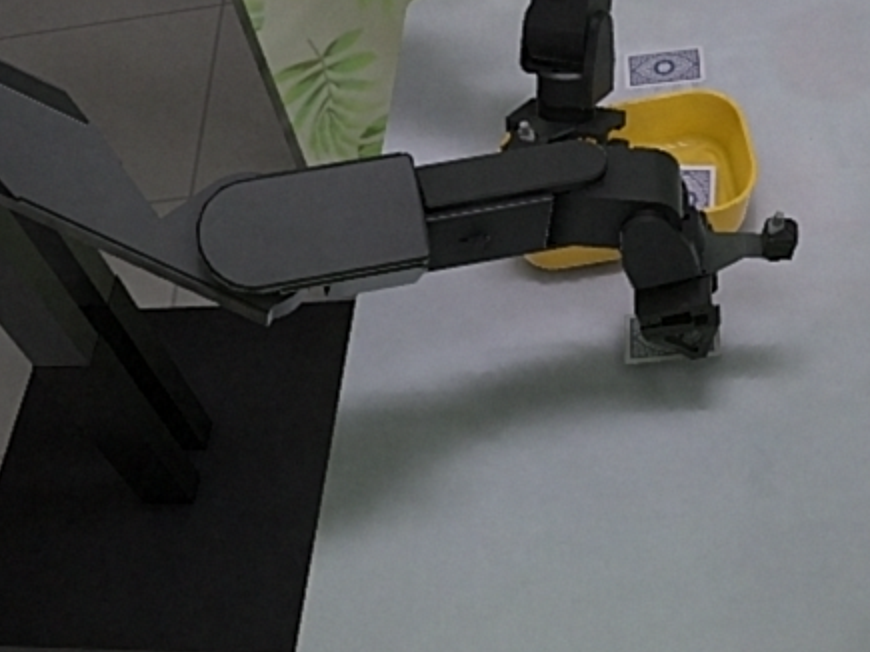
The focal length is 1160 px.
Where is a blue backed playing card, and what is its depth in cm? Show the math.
Location: (683, 71)
Edges: (624, 71), (703, 63)
Size in the image = sqrt((703 - 624)**2 + (71 - 63)**2) = 79 px
Real size ~ 8.6 cm
Distance from the camera = focal length * real size / size in the image = 1160 * 8.6 / 79 = 126.3 cm
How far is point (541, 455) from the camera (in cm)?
106.6
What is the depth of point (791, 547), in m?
0.976
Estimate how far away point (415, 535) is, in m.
1.049
